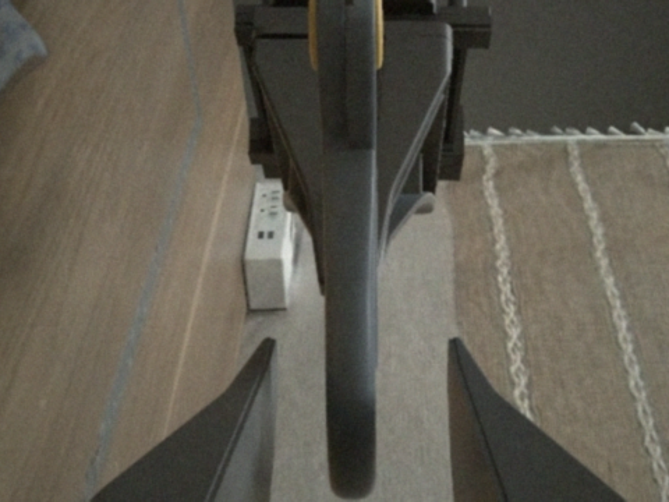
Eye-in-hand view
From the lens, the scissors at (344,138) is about 19.4 cm away.
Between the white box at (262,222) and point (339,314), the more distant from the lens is the white box at (262,222).
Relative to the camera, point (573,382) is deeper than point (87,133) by 35.9 cm.
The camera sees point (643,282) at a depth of 93.8 cm.
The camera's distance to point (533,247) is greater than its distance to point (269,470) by 79.6 cm.
